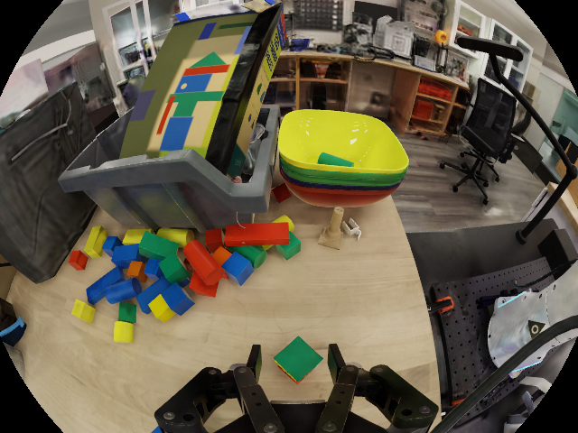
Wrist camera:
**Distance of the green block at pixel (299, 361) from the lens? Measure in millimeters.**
147 mm

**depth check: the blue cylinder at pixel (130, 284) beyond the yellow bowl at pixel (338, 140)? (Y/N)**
N

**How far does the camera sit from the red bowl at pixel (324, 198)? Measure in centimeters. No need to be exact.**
31 cm

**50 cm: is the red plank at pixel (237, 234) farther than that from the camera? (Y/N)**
N

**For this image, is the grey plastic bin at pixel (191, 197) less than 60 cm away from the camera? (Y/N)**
Y

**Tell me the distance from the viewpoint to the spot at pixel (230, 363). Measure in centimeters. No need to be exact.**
21 cm

